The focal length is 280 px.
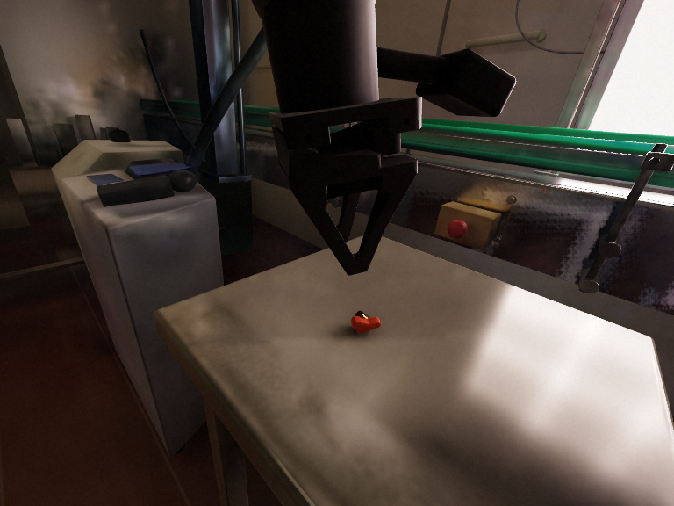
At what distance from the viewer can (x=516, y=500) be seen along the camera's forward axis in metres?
0.13

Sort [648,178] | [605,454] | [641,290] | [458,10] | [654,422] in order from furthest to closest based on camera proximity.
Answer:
[458,10] → [641,290] → [648,178] → [654,422] → [605,454]

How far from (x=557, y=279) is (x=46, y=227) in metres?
2.48

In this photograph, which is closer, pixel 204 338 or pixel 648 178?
pixel 204 338

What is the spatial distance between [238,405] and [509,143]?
24.12 inches

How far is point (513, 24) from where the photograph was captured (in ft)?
3.56

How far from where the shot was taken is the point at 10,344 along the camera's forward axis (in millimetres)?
1094

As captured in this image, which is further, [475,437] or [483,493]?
[475,437]

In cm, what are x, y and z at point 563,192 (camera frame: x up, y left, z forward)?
(10.6, -40.0, 49.5)

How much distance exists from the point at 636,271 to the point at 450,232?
0.958 feet

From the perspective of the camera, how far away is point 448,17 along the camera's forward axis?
1.22 metres

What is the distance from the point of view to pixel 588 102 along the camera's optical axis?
619mm

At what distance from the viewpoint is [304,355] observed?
0.19m

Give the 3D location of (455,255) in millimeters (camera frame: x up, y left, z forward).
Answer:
(-12, -625, 1476)

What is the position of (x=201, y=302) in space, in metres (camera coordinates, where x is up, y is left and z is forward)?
(-0.042, 0.114, 0.235)

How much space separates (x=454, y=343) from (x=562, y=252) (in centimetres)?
45.0

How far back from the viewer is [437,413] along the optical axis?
0.533 ft

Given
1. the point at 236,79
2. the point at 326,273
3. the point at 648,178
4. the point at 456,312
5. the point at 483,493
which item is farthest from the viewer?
the point at 236,79

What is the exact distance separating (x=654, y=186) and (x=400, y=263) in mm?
657

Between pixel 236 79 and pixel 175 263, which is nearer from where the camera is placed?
pixel 175 263

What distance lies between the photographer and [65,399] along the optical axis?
36.14 inches

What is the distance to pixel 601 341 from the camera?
236mm

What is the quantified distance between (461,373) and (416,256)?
18.5cm
